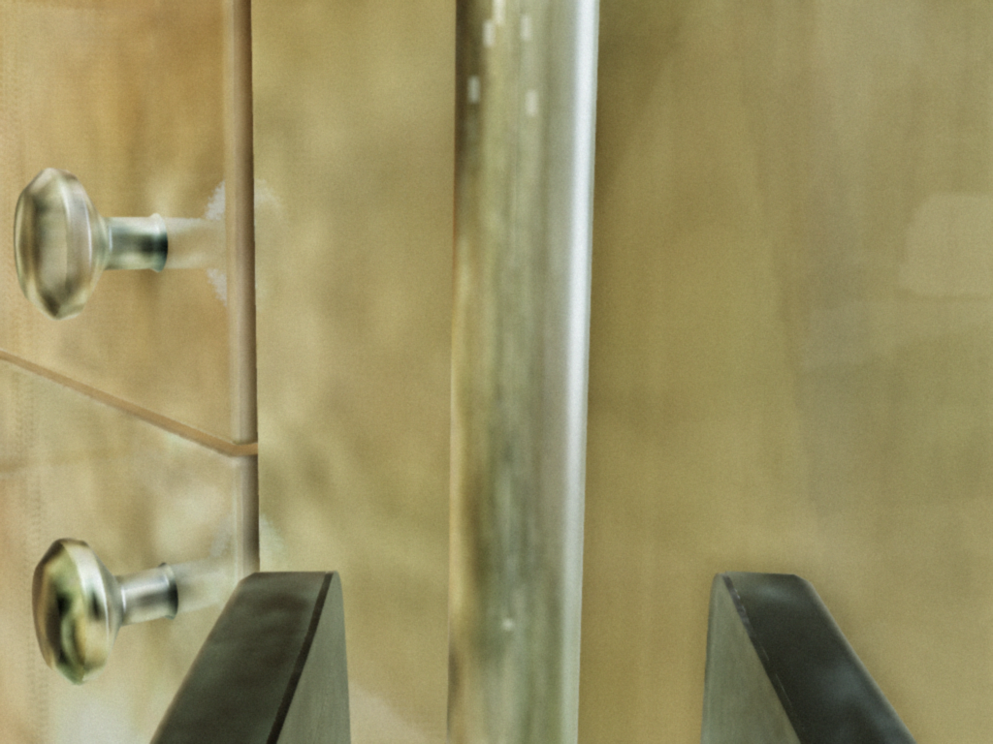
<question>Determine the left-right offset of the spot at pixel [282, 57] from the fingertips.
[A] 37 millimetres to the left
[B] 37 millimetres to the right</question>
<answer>A</answer>
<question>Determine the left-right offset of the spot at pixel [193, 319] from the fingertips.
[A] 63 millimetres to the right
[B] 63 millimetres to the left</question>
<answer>B</answer>
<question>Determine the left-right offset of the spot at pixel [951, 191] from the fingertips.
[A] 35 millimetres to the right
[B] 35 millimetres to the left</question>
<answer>A</answer>
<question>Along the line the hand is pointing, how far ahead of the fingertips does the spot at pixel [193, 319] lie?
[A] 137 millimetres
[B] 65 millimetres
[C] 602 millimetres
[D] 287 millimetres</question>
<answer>A</answer>
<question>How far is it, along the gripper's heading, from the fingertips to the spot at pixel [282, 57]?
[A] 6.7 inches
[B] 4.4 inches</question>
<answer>B</answer>
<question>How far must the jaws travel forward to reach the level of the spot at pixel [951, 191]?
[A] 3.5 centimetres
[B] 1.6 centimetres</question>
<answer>B</answer>
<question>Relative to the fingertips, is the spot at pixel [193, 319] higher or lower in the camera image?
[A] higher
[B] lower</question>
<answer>A</answer>
